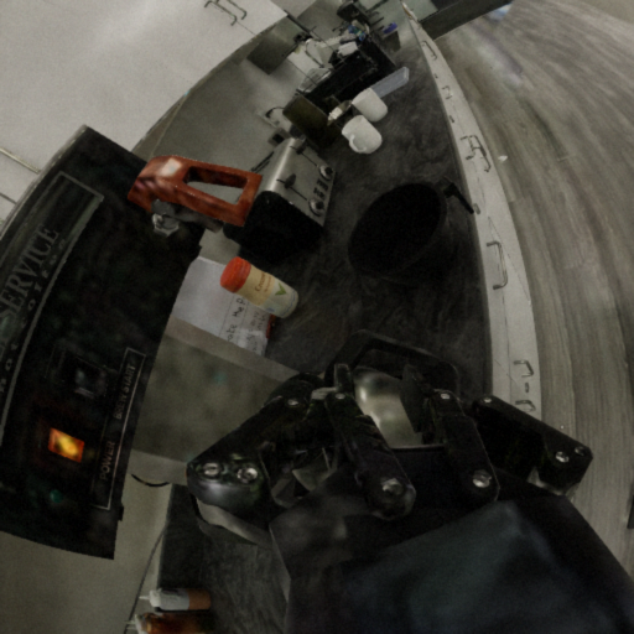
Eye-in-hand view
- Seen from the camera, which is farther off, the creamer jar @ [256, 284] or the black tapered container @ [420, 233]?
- The creamer jar
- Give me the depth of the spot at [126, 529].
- 48.8 centimetres
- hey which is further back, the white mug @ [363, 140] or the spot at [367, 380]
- The white mug @ [363, 140]
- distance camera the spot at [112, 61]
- 33.8 centimetres
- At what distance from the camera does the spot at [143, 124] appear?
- 38.3 centimetres
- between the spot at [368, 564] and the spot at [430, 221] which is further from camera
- The spot at [430, 221]
